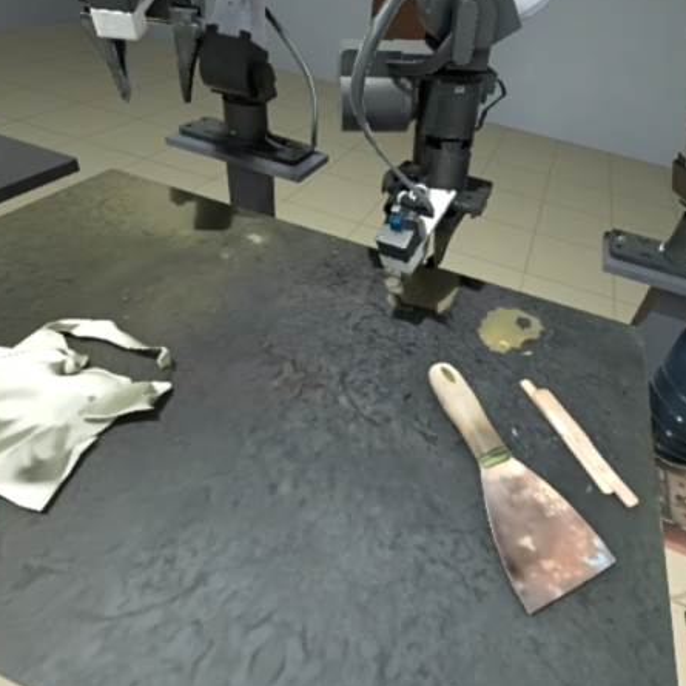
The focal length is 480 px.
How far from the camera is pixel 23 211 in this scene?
0.598 m

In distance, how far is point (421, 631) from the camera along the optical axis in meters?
0.297

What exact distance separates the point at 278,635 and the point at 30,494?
0.180 metres

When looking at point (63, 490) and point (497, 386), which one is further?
point (497, 386)

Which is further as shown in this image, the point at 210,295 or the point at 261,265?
the point at 261,265

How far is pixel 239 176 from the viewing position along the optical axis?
75.3 cm

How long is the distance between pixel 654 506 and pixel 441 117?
0.359 m

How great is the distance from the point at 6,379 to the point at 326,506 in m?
0.251

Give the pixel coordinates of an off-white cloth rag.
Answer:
(28, 424)

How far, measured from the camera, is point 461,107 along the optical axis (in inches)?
14.82

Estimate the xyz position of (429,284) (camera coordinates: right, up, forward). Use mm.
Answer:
(102, 69, 534)

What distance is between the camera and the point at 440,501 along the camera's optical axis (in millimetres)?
352

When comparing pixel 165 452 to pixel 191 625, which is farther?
pixel 165 452

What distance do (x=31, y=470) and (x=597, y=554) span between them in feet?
1.246

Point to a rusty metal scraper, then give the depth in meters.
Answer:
(543,527), 0.329 meters

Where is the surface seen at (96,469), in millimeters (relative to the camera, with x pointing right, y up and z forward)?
(-161, -81, 372)

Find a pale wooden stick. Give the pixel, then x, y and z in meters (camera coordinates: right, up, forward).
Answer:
[583,447], at (0.200, -0.086, 0.378)

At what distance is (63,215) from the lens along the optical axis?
1.960ft

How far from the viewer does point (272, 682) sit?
285 millimetres

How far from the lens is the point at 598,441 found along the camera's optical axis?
38.8 cm
